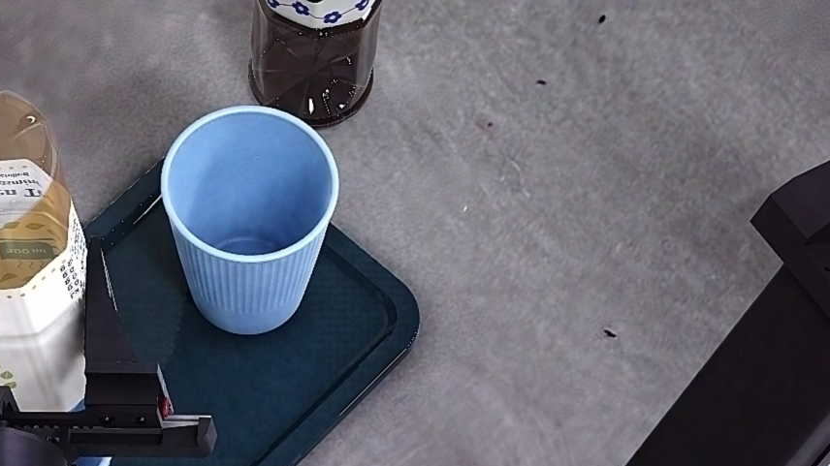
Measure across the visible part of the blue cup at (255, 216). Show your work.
Physical span ≈ 7.9 cm
Edges: (175, 240), (338, 192)
Span in the image = sqrt((338 - 175)^2 + (240 - 192)^2) = 170 px
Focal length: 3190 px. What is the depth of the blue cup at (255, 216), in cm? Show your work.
Distance from the camera = focal length * physical span / span in the image = 3190 * 7.9 / 170 = 148.2 cm
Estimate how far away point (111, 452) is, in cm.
126.2
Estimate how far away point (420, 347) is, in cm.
157.4
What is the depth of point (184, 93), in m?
1.63
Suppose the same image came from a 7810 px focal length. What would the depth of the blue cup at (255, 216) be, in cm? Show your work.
Distance from the camera = focal length * physical span / span in the image = 7810 * 7.9 / 170 = 362.9 cm
